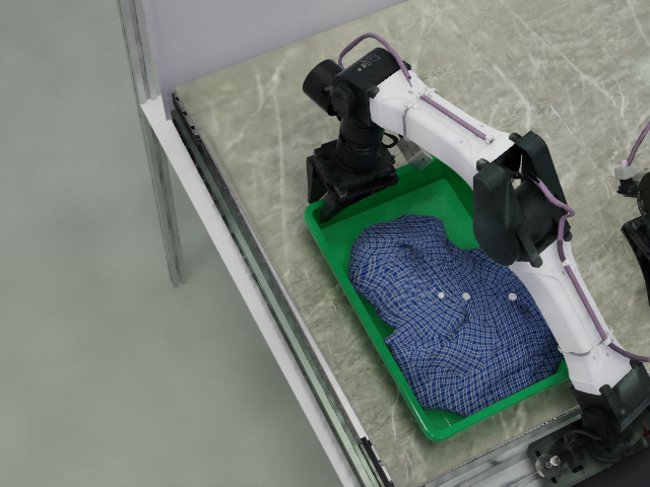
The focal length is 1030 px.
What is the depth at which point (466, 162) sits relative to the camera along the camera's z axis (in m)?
1.14

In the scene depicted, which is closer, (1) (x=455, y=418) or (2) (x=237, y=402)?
(1) (x=455, y=418)

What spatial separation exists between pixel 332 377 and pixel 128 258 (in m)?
1.02

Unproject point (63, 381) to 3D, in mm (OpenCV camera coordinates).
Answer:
(-545, 289, 2153)

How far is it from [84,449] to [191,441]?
214 mm

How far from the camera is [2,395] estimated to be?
7.000 feet

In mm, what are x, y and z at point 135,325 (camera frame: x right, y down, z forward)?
(-407, 176, 2221)

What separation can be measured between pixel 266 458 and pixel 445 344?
872mm

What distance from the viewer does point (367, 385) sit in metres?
1.38

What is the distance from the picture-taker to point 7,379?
2150 mm

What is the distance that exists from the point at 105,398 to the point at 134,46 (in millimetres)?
878

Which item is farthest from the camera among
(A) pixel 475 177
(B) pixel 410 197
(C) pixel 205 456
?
(C) pixel 205 456

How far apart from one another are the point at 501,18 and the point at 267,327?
2.105ft

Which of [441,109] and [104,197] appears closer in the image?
[441,109]

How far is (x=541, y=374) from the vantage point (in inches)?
53.41

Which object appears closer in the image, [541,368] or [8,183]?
[541,368]

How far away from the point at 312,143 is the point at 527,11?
1.452 feet

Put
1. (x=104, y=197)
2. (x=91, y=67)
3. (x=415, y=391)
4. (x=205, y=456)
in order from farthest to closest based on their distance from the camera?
1. (x=91, y=67)
2. (x=104, y=197)
3. (x=205, y=456)
4. (x=415, y=391)

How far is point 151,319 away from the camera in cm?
223.0

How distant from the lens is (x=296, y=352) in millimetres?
1440

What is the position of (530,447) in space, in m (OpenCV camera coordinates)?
(0.263, 0.262, 1.326)

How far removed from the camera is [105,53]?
256.0cm

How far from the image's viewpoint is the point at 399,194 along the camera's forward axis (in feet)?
4.95
